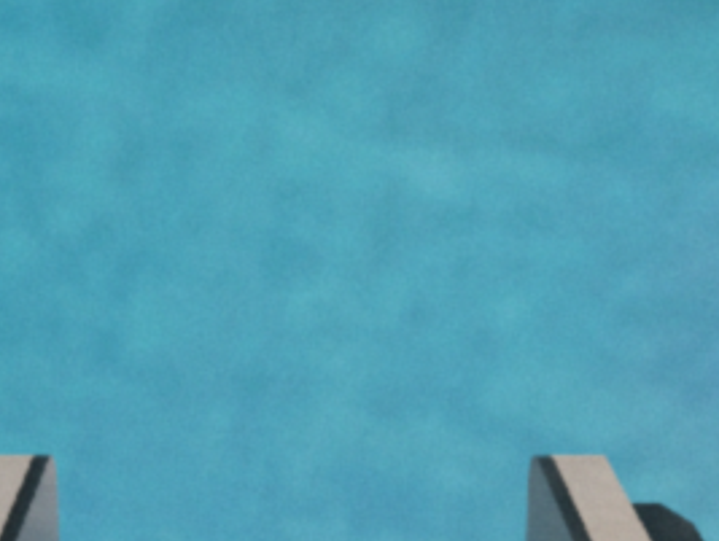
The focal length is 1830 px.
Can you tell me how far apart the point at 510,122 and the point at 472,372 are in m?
0.060

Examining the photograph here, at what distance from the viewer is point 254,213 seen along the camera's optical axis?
0.394 metres

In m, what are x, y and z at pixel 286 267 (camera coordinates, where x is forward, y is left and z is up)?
(0.400, 0.016, 0.001)

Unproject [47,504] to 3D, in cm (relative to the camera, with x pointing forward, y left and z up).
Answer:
(17.3, 3.0, -2.2)

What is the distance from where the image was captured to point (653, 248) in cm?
40.4

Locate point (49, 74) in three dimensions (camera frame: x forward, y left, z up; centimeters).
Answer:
(37.8, 6.4, 4.1)

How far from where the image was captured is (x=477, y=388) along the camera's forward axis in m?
0.415

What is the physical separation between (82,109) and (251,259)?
5.0cm

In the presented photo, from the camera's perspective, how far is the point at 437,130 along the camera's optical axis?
0.389 m

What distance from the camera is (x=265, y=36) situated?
1.241 ft

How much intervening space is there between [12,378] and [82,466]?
0.089ft

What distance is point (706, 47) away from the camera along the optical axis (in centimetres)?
38.6

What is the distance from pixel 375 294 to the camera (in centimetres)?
40.4

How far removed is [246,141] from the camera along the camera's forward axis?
15.25 inches

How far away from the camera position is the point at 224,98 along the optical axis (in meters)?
0.383
